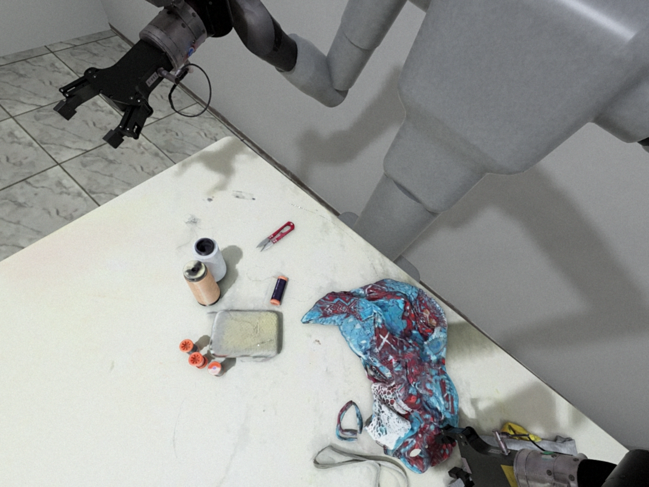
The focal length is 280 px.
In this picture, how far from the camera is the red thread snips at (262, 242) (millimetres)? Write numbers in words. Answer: six hundred fifteen millimetres
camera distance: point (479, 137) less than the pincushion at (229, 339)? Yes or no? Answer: yes
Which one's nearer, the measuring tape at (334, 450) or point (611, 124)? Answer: point (611, 124)
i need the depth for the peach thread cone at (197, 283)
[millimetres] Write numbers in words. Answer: four hundred forty-one millimetres
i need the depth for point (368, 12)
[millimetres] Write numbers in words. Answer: four hundred sixty-nine millimetres
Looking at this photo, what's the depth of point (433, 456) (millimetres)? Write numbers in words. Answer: four hundred eighty-five millimetres
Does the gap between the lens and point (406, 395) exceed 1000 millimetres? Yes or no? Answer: no
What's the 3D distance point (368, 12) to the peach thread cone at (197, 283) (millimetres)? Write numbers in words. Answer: five hundred twenty-nine millimetres
